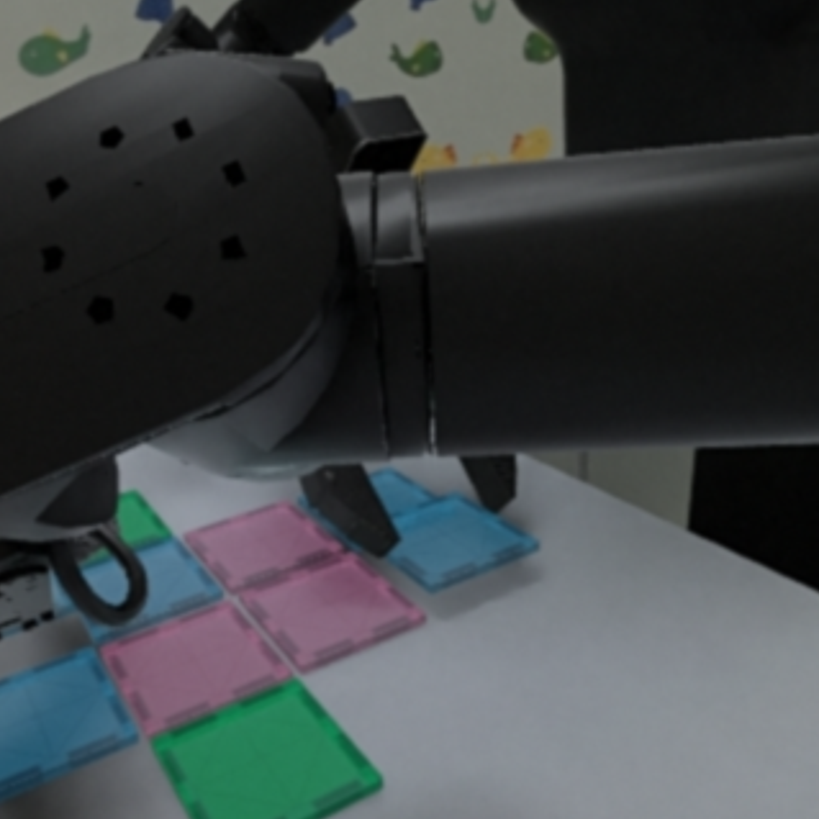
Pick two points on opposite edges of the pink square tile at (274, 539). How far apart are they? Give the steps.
Actual span ~ 7.7 cm
Edge pixels: (205, 565), (317, 523)
Apparent span = sqrt((317 - 205)**2 + (565 - 523)**2) = 120 px
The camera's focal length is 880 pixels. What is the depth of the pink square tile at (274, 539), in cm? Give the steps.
Distance = focal length * actual span / apparent span = 880 * 7.7 / 120 = 56.5 cm
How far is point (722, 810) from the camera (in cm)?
33.6
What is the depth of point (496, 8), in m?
1.14
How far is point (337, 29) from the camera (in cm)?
104.8
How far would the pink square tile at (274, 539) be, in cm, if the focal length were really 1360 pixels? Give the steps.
Distance = focal length * actual span / apparent span = 1360 * 7.7 / 120 = 87.3 cm
